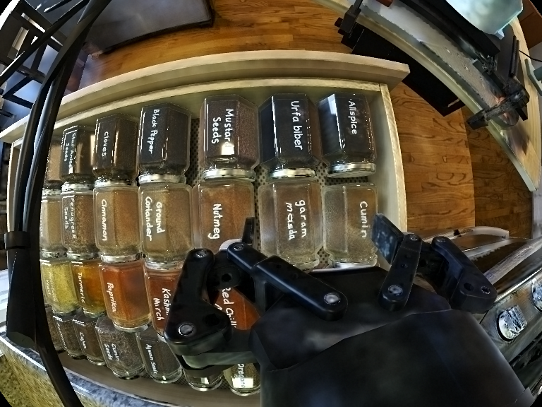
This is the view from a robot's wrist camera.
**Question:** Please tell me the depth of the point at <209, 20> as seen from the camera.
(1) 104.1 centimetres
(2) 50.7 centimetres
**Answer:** (1) 104.1 centimetres

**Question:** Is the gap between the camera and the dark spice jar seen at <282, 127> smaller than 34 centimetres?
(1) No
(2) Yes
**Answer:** (2) Yes

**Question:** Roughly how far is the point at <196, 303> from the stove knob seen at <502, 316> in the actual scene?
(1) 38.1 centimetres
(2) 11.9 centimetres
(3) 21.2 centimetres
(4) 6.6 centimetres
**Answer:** (1) 38.1 centimetres

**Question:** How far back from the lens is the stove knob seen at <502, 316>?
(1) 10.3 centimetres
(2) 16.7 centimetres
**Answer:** (2) 16.7 centimetres

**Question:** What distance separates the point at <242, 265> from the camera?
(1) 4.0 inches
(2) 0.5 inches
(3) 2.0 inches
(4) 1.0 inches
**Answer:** (1) 4.0 inches

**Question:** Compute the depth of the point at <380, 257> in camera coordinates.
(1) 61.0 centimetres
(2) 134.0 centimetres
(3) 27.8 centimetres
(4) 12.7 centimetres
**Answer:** (3) 27.8 centimetres

